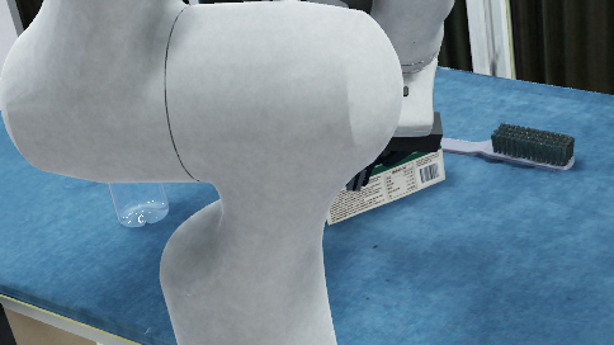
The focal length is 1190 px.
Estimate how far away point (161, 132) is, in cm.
70.4
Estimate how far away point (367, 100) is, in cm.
69.1
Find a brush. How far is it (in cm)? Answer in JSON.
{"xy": [505, 145], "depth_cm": 131.1}
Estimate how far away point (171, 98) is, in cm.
69.5
